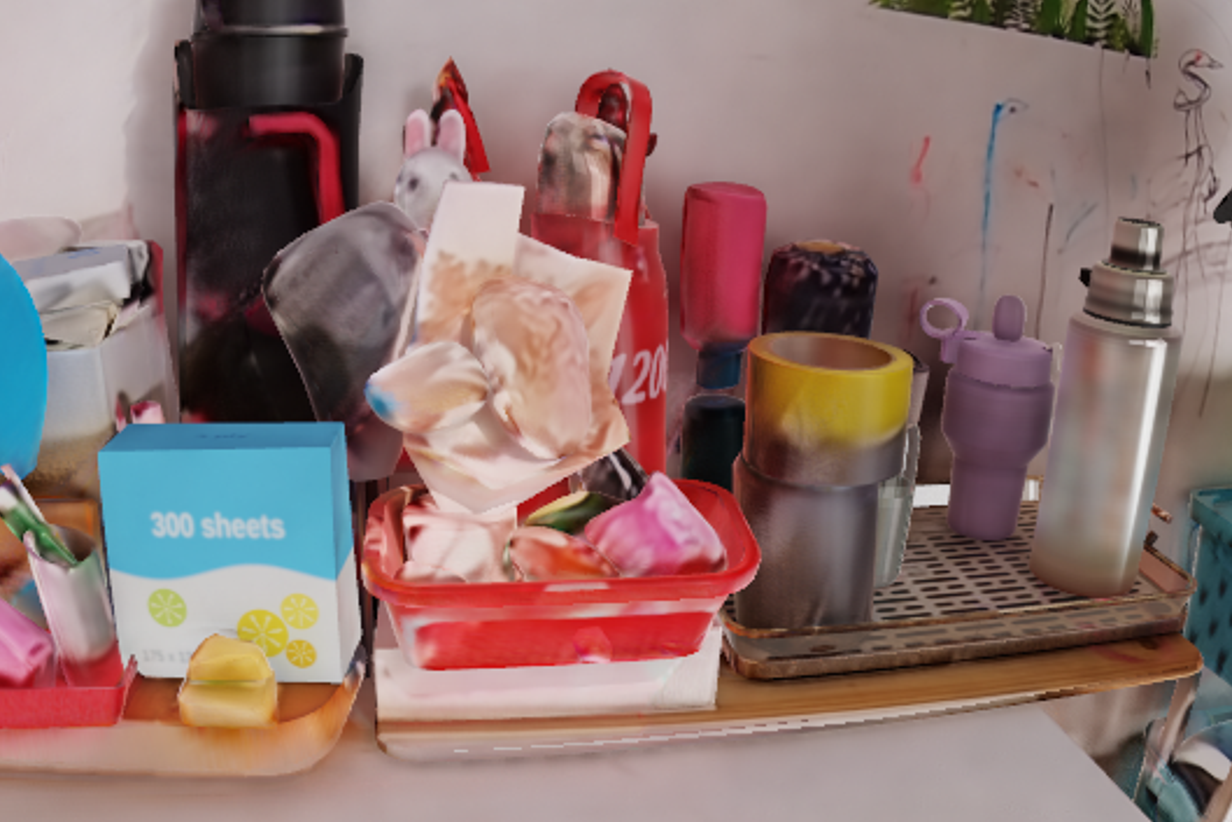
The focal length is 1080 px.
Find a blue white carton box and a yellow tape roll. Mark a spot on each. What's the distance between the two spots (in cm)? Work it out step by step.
Blue white carton box: at (280, 550), depth: about 55.0 cm
Yellow tape roll: at (816, 406), depth: about 62.3 cm
Offset across the image: about 30.5 cm
Depth offset = 62.3 - 55.0 = 7.3 cm
Straight-line distance = sqrt(offset across the image^2 + depth offset^2) = sqrt(30.5^2 + 7.3^2) = 31.4 cm
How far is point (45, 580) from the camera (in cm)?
50.4
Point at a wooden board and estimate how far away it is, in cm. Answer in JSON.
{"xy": [904, 692], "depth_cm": 65.8}
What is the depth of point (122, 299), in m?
0.611
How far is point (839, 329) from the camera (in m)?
0.761
